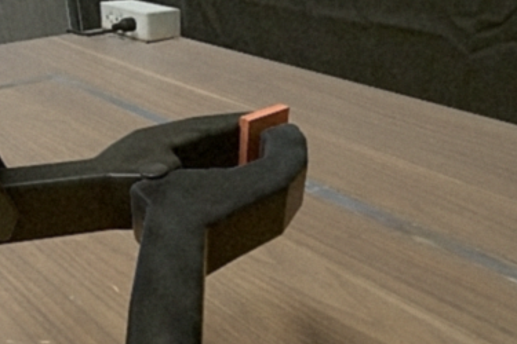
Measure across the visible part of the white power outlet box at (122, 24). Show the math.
Physical size ≈ 7.1 cm
Opposite edges: (121, 39), (126, 0)
Size in pixels = √((126 − 121)² + (39 − 0)²) = 39 px
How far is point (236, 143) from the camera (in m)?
0.210
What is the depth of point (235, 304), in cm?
28.6
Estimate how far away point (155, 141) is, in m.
0.191
